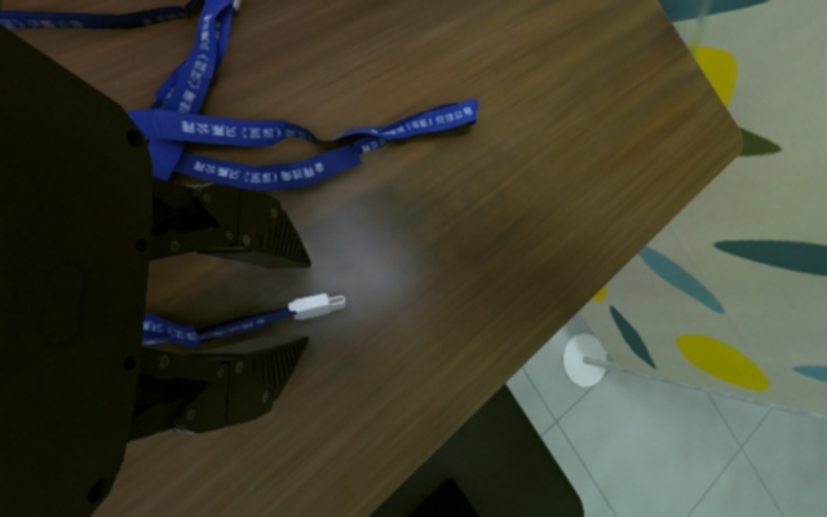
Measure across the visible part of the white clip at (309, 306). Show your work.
True size ≈ 4.1 cm
Opposite edges: (290, 311), (344, 299)
Apparent size = √((344 − 290)² + (311 − 299)²) = 55 px
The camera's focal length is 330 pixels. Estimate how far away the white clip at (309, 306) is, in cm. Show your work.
Distance from the camera = focal length × true size / apparent size = 330 × 4.1 / 55 = 24.6 cm
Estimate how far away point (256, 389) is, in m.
0.14
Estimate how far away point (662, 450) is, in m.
1.21
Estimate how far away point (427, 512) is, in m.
0.63
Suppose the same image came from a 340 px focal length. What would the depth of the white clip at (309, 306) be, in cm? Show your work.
Distance from the camera = focal length × true size / apparent size = 340 × 4.1 / 55 = 25.3 cm
